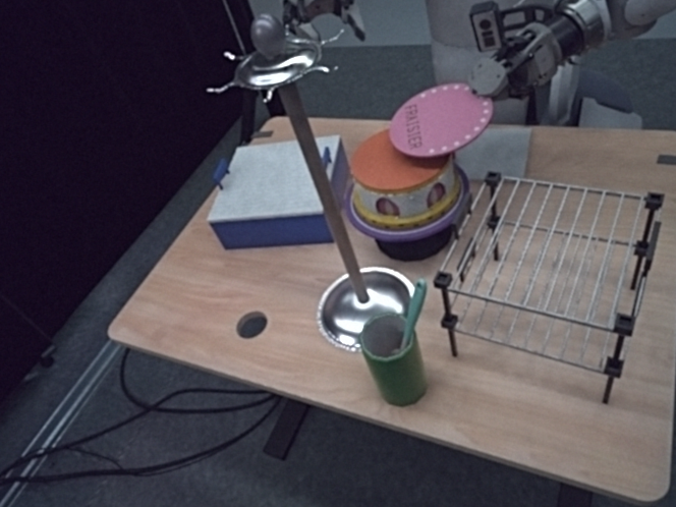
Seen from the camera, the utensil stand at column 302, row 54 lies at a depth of 0.477 m.
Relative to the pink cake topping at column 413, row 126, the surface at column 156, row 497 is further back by 0.574 m.
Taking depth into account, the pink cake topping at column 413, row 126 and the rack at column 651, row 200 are 0.301 m apart.
